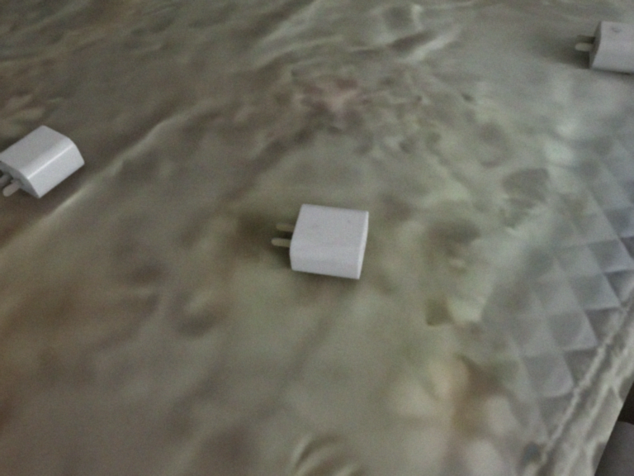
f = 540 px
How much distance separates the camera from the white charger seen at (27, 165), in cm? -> Roughly 37.9 centimetres from the viewpoint.
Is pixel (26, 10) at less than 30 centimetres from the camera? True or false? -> false
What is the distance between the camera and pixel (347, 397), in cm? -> Maybe 29.0 centimetres.
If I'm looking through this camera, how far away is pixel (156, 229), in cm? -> The camera is 37.3 centimetres from pixel (156, 229).
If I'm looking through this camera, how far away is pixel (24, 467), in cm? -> It's about 27.4 centimetres away.
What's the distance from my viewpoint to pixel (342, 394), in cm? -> It's roughly 29.1 centimetres from the lens.
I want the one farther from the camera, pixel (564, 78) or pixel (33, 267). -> That would be pixel (564, 78).
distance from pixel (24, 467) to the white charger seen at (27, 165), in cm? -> That's roughly 20.6 centimetres.
